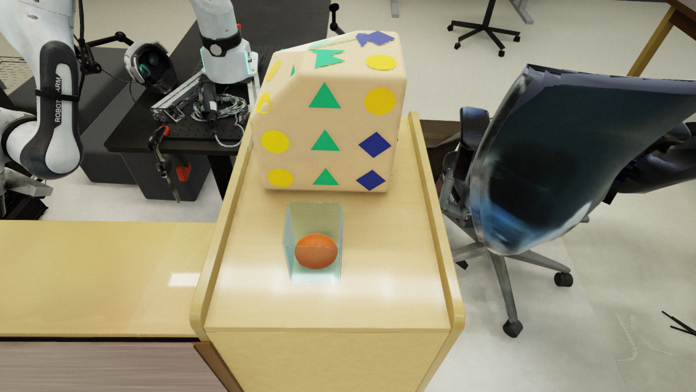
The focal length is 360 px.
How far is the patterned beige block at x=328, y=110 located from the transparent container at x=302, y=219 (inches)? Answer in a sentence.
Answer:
The distance of the patterned beige block at x=328, y=110 from the transparent container at x=302, y=219 is about 5.0 inches.
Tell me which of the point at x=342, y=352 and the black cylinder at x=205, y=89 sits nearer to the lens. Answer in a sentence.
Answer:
Of the two, the point at x=342, y=352 and the black cylinder at x=205, y=89, the one nearest the camera is the point at x=342, y=352.
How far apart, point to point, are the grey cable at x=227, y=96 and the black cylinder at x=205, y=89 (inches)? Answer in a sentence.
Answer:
The distance separating the grey cable at x=227, y=96 and the black cylinder at x=205, y=89 is roughly 2.7 inches.
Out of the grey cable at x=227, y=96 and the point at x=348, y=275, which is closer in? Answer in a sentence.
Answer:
Checking the grey cable at x=227, y=96 against the point at x=348, y=275, the one with less depth is the point at x=348, y=275.
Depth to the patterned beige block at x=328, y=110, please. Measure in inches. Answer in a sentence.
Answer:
In this image, the depth of the patterned beige block at x=328, y=110 is roughly 15.9 inches.
